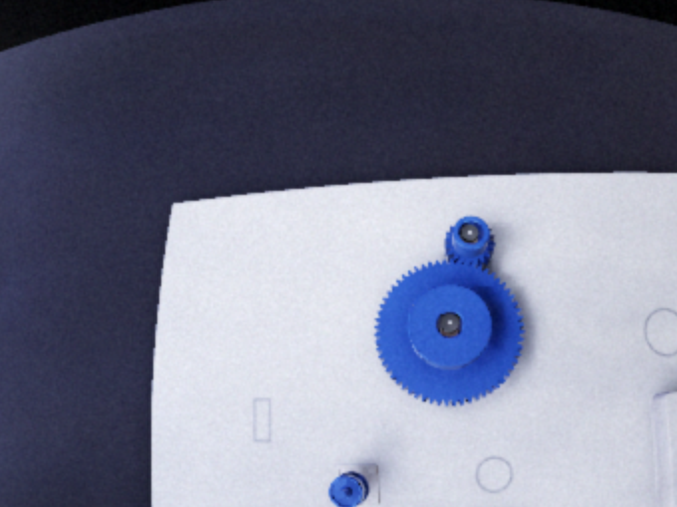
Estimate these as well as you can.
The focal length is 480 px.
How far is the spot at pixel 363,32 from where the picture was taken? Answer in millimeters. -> Somewhere near 282 mm.
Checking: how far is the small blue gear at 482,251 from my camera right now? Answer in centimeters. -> About 19.5 cm.
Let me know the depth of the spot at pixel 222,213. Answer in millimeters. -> Roughly 243 mm.
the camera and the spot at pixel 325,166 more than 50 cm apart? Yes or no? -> No.
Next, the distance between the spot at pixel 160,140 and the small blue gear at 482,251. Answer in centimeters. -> I'd say 20.6 cm.
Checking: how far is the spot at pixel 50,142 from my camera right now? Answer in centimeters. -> The spot at pixel 50,142 sits about 31.0 cm away.
